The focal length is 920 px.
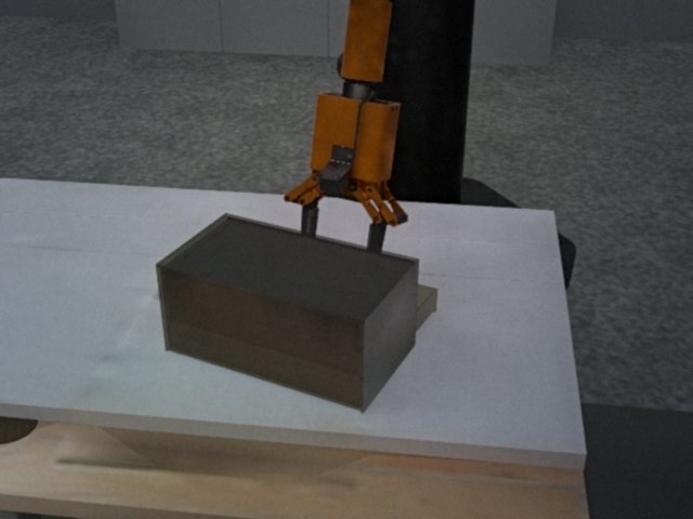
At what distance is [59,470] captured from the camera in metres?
0.829

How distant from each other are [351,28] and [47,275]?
468mm

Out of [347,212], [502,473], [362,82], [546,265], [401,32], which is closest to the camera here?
[502,473]

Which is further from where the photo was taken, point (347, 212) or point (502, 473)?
point (347, 212)

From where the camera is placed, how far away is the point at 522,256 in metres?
1.135

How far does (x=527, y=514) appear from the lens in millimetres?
784

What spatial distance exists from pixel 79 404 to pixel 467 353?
1.282 ft

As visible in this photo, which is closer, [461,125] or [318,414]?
[318,414]

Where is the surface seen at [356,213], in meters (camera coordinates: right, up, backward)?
(0.014, 0.062, -1.237)

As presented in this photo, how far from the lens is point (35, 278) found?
1087 mm

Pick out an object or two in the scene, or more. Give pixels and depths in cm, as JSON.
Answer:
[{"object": "drawer box", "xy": [316, 301], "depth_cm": 85.3}]

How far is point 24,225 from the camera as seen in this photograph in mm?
1205

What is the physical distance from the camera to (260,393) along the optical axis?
0.897 meters

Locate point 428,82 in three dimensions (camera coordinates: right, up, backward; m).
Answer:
(0.123, 0.266, -1.383)

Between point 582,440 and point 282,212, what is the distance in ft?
1.811

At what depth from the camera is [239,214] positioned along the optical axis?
1.234 metres

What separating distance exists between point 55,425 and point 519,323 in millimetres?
491

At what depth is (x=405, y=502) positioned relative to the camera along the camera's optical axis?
79.6cm
